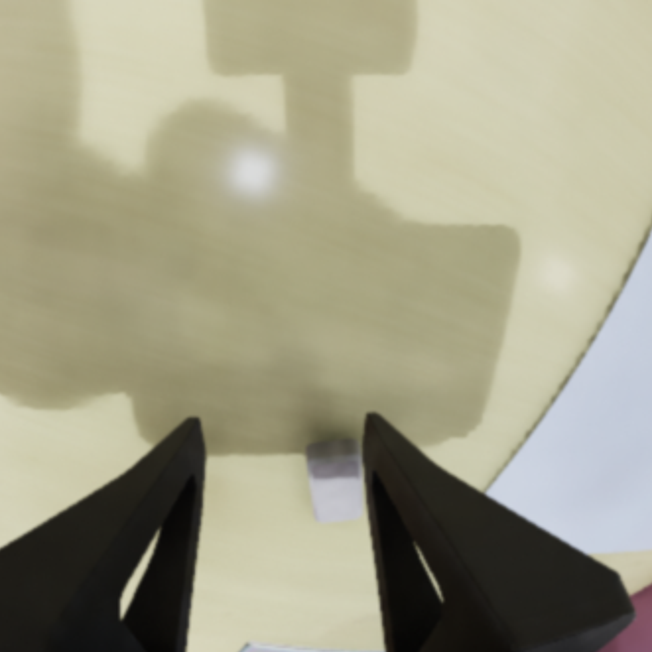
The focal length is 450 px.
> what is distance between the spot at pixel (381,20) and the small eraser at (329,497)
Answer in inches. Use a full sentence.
The estimated distance from the small eraser at (329,497) to the spot at pixel (381,20) is 5.3 in.
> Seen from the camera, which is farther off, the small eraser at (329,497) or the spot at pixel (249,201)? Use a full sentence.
As for the small eraser at (329,497) and the spot at pixel (249,201), the farther away is the small eraser at (329,497).
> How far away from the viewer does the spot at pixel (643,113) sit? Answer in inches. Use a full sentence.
The camera depth at the spot at pixel (643,113) is 3.8 in.
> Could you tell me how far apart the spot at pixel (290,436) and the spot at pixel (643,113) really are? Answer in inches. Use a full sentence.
The 3D distance between the spot at pixel (290,436) and the spot at pixel (643,113) comes to 5.7 in.
